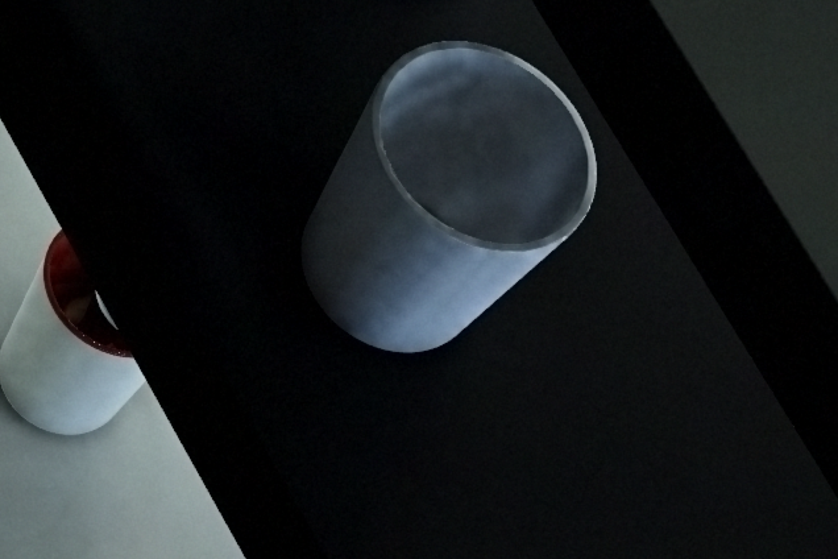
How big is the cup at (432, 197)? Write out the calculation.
Real span ≈ 12.1 cm
Opposite edges: (322, 308), (550, 80)
Span in pixels = sqrt((550 - 322)^2 + (308 - 80)^2) = 322 px
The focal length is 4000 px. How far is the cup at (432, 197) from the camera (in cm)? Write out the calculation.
Depth = focal length * real span / span in pixels = 4000 * 12.1 / 322 = 150.3 cm
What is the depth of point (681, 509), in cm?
152.6
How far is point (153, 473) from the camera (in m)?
2.225
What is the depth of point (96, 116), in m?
1.515
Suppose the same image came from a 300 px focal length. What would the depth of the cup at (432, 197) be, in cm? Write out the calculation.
Depth = focal length * real span / span in pixels = 300 * 12.1 / 322 = 11.3 cm
